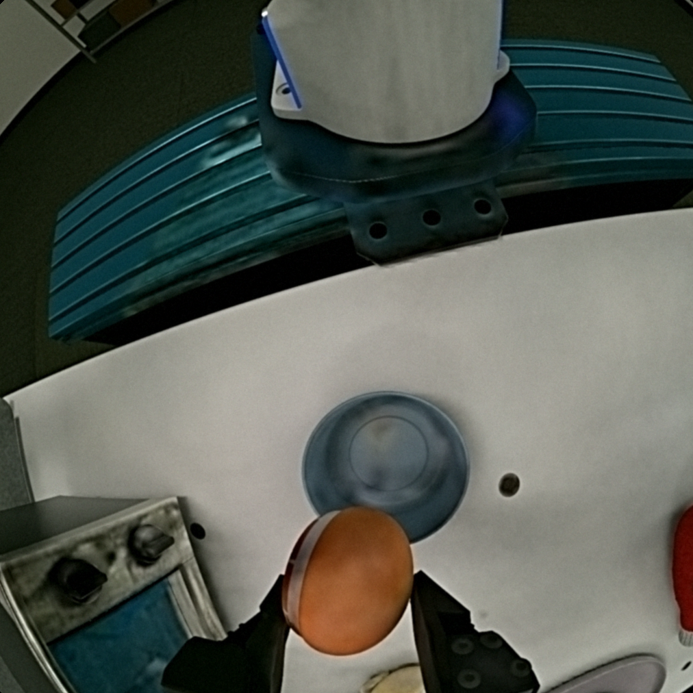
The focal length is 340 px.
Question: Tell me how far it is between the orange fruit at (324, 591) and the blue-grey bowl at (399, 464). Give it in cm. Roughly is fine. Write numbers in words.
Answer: eighteen centimetres

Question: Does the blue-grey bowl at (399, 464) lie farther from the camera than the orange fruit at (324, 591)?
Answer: yes

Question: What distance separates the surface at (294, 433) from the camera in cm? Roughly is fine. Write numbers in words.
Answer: twenty-eight centimetres

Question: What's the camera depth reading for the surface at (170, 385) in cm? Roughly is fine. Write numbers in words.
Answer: thirty-one centimetres

